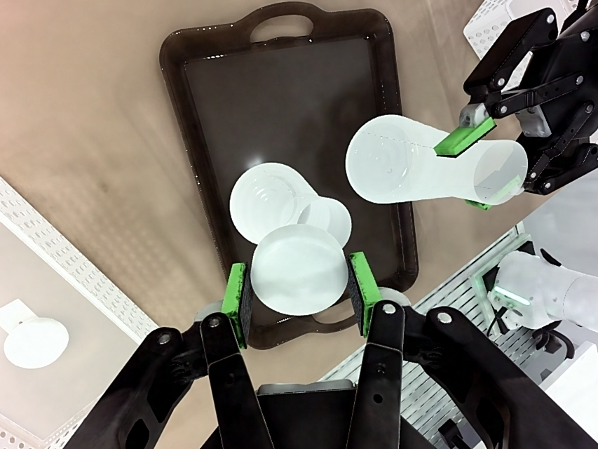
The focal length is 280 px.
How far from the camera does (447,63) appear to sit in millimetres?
442

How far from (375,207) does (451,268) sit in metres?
0.209

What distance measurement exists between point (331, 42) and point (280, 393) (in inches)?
15.81

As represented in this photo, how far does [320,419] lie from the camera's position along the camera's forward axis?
8.1 cm

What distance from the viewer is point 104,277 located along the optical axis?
1.047ft

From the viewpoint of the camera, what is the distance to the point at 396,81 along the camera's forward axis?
0.386 m

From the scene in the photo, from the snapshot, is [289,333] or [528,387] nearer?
[528,387]

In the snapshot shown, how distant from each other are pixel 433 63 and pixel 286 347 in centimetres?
47.8

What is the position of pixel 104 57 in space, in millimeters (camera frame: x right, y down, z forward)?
(-204, -175, 289)

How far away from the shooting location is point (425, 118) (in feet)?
1.463

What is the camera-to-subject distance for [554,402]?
8.0cm

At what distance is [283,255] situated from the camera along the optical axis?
0.472 ft

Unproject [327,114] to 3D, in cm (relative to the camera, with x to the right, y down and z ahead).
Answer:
(3.7, -14.6, 38.2)

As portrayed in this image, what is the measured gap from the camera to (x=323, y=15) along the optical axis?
334 millimetres

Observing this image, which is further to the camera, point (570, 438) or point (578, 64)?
point (578, 64)

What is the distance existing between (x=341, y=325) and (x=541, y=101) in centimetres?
33.1

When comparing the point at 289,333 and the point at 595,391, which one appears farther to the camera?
the point at 595,391
